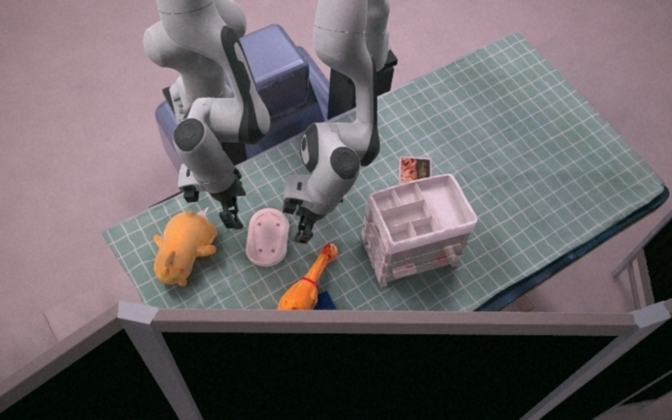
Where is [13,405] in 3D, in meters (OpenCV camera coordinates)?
(-0.303, 0.184, 0.669)

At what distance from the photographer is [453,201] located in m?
1.710

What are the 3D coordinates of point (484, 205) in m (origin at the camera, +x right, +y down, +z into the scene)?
(0.403, -0.013, 1.930)

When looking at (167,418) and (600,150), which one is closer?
(167,418)

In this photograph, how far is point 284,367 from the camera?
81.3cm

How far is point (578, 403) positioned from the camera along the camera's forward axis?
127.5cm

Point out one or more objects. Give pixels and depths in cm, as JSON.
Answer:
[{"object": "orange rubber chicken", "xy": [292, 300], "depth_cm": 165.8}, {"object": "yellow-orange animal toy", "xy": [189, 238], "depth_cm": 172.6}, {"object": "white drawers", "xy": [439, 212], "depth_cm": 169.4}]

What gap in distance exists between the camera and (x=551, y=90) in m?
2.137

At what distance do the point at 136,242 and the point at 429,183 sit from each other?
0.760m

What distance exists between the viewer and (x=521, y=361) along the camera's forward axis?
810 mm

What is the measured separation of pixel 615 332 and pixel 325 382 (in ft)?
1.142

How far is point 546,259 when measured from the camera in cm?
185.6

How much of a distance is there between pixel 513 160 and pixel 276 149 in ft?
2.192

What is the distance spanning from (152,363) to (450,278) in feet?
3.733

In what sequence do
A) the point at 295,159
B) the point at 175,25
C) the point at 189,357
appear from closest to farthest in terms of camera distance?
the point at 189,357 → the point at 175,25 → the point at 295,159

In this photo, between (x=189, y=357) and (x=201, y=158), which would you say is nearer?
(x=189, y=357)

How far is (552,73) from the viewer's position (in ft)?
7.119

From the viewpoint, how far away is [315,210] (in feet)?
5.339
